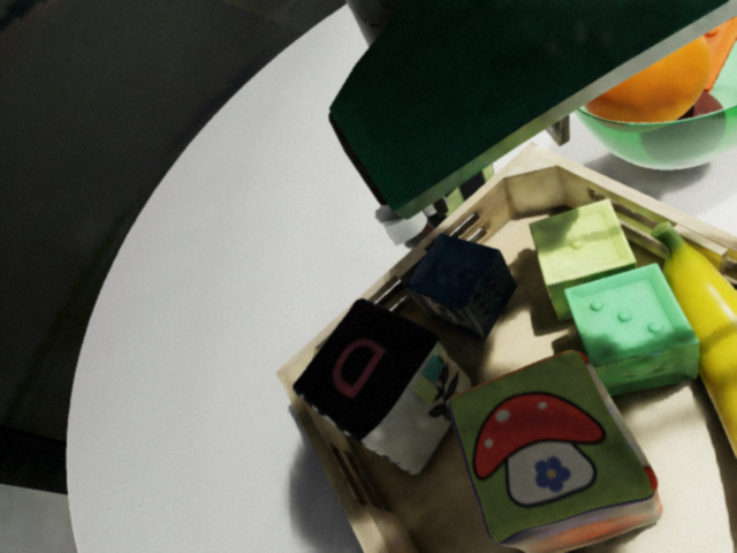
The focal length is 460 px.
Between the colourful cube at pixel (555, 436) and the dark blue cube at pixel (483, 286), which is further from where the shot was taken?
the dark blue cube

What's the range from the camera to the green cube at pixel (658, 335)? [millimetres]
252 mm

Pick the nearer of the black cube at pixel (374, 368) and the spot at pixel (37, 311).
the black cube at pixel (374, 368)

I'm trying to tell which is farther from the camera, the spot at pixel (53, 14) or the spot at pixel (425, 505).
the spot at pixel (53, 14)

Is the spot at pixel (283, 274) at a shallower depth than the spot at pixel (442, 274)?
no

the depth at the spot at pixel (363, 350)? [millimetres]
304 mm

